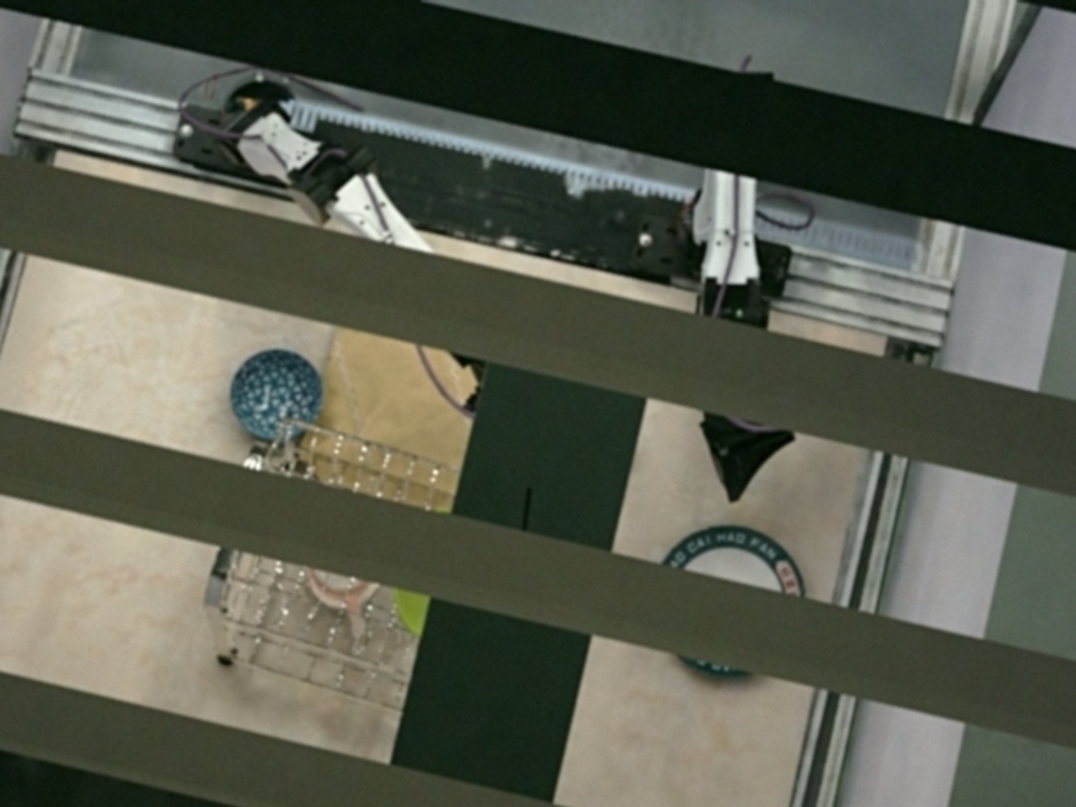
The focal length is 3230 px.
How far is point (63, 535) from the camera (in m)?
4.116
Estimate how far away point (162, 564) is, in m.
4.107
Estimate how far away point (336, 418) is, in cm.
412.6
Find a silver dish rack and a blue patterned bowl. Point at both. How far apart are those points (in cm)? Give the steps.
Silver dish rack: pixel (213, 611), depth ≈ 373.4 cm
Blue patterned bowl: pixel (297, 390), depth ≈ 413.0 cm
Gap across the image ≈ 28.5 cm
Depth gap = 413.0 − 373.4 = 39.6 cm
Distance = √(gap across the image² + depth gap²) = √(28.5² + 39.6²) = 48.8 cm
